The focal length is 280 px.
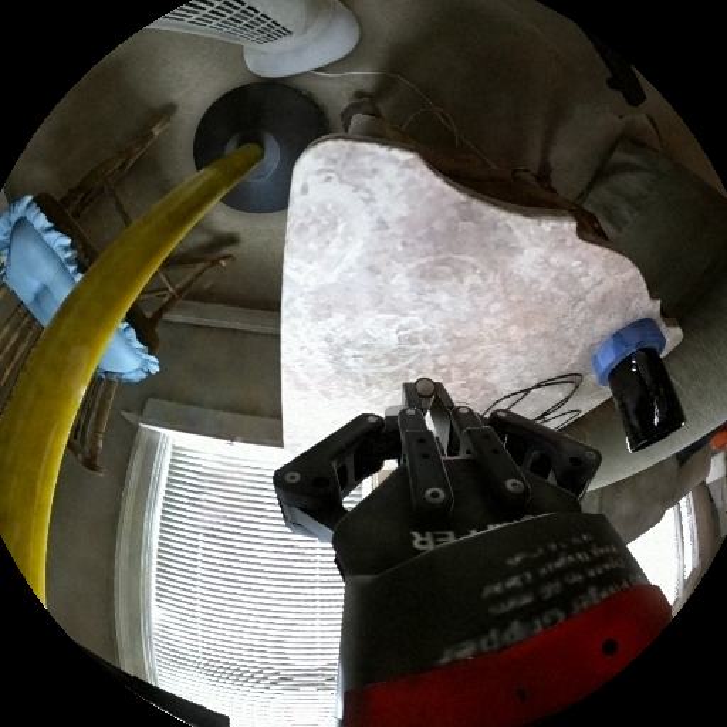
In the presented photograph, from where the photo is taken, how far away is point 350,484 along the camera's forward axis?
10.9 centimetres

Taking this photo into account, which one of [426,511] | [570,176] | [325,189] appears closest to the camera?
[426,511]

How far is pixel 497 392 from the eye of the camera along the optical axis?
319 millimetres

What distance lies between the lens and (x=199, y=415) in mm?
691

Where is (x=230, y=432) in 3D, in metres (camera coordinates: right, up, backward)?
(-0.369, -0.192, -0.693)

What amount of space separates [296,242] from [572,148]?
2.660ft

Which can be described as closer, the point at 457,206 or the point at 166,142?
the point at 457,206

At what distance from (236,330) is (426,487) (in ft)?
3.125

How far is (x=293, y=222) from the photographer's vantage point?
0.144 m

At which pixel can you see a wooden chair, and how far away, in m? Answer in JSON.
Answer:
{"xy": [80, 242], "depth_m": 0.261}

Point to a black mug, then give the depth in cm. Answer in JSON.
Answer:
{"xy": [651, 389], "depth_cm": 15.1}

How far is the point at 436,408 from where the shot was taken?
15.2cm

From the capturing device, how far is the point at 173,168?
484mm

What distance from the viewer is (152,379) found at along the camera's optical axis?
70.5 centimetres

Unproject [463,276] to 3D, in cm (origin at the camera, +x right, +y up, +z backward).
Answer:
(6.9, 6.0, -17.6)

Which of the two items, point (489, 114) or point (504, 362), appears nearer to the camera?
point (504, 362)

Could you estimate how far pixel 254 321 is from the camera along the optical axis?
91.8cm

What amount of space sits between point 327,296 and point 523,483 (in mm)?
169

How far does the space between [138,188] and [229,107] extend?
39.2 cm

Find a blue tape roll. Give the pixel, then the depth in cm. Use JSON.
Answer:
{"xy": [602, 361], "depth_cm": 23.1}
